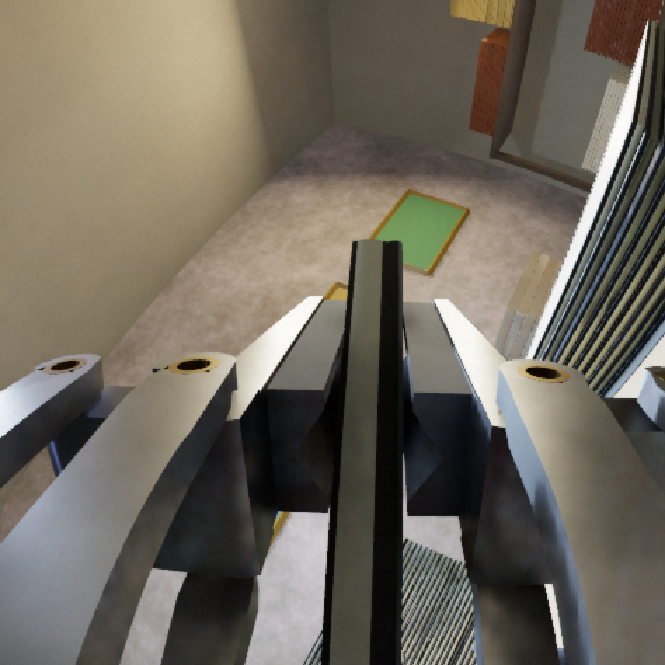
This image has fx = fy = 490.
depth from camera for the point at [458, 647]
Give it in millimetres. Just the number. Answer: 806
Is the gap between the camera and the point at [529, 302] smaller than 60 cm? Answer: No.
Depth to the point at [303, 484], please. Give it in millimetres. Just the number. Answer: 66
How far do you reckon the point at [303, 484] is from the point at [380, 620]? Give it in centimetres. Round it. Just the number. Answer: 2
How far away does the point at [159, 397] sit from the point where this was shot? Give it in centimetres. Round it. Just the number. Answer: 4
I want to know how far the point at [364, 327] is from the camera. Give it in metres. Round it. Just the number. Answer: 0.09
